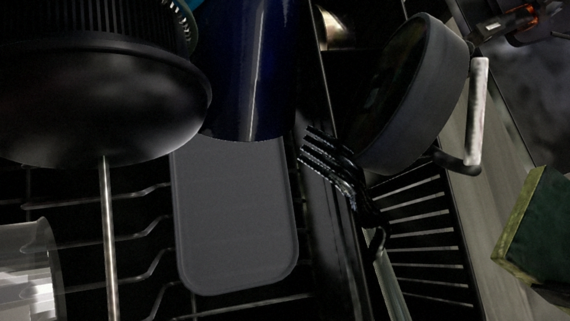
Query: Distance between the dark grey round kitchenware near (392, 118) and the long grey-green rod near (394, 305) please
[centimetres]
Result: The straight-line distance between the dark grey round kitchenware near (392, 118) and the long grey-green rod near (394, 305) is 10.4 cm.
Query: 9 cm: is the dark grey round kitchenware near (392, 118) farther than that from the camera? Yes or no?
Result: Yes.
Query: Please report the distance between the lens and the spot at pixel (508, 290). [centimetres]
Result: In camera coordinates, the spot at pixel (508, 290) has a depth of 129.8 cm.
